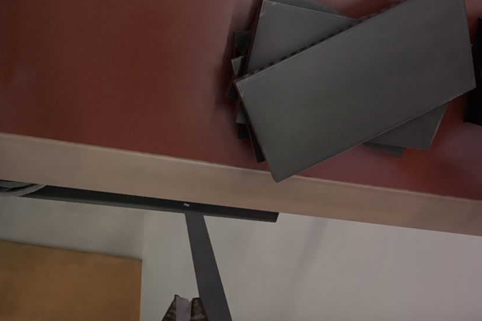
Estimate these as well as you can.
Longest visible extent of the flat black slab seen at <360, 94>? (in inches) 6.8
